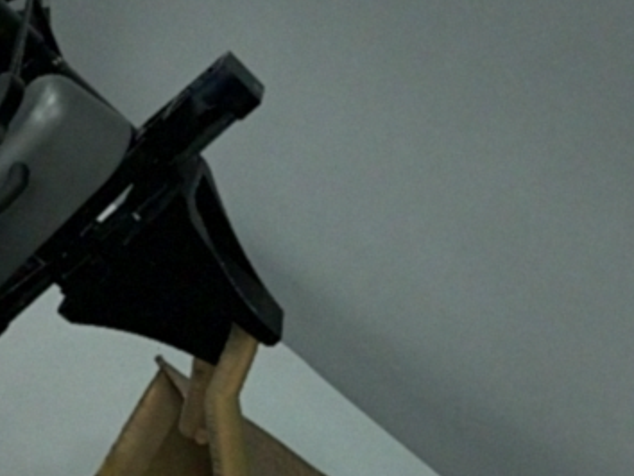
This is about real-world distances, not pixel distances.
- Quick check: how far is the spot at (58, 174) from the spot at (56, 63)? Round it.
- 8cm
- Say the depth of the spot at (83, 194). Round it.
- 20cm
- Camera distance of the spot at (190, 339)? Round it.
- 29cm
